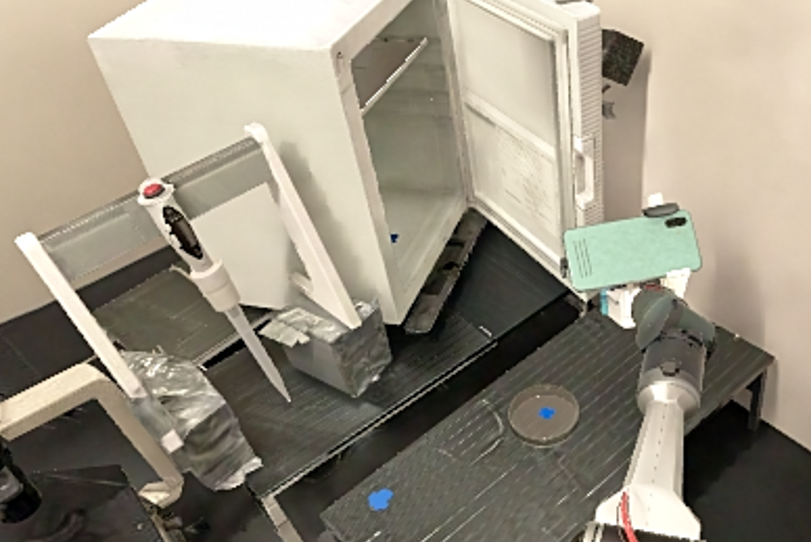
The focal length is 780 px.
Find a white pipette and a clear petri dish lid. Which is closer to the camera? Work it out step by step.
White pipette: pixel (214, 283), depth ≈ 89.0 cm
Clear petri dish lid: pixel (548, 421), depth ≈ 100.6 cm
Compare the depths: 89.0 < 100.6
Closer: white pipette
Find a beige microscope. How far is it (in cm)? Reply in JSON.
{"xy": [82, 530], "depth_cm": 94.3}
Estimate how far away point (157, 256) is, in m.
1.694
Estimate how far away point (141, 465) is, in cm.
124.3
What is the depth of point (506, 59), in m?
1.053
